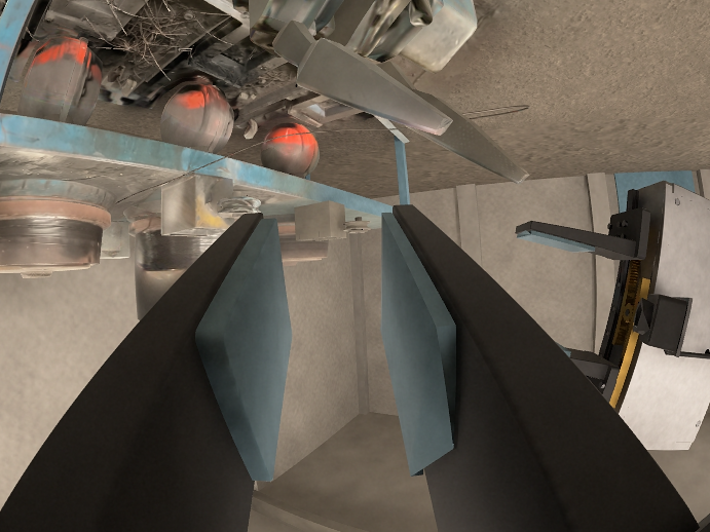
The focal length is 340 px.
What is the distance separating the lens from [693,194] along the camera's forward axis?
4.82 inches

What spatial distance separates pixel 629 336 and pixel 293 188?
55.40 inches

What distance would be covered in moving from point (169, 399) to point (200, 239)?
4.778 feet

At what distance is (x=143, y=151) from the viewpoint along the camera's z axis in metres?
0.800

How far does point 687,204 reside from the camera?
0.406ft

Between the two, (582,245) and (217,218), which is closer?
(582,245)

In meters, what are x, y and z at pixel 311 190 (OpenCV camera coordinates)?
(-0.201, -0.353, 1.555)

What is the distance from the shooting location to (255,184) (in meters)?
1.222

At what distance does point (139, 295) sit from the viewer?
4.333ft

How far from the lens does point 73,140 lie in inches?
23.80

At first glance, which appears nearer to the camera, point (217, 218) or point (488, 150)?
point (488, 150)

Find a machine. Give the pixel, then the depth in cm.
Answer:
(351, 6), 17.8 cm

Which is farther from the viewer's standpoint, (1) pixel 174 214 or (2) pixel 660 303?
(1) pixel 174 214

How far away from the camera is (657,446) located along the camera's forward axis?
0.126 meters

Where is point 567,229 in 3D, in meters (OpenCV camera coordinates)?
(0.107, -0.018, 0.147)

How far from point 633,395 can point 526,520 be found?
19.1 cm

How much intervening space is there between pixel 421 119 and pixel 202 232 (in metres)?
1.169

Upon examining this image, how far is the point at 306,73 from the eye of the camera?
0.405 feet
